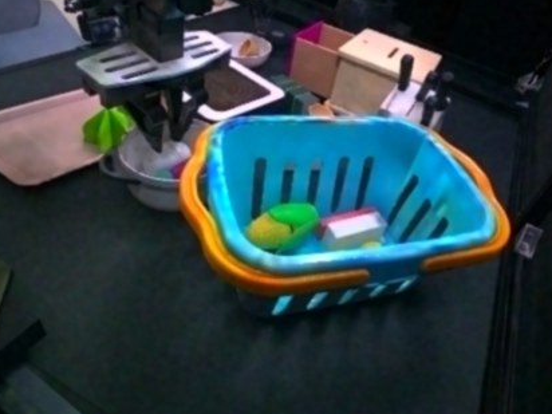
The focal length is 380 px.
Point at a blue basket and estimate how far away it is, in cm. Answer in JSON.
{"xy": [483, 220], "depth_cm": 33.4}
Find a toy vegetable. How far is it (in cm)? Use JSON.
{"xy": [292, 216], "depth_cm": 39.7}
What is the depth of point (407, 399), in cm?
32.6
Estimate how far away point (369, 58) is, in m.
0.608
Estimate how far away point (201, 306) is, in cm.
35.2
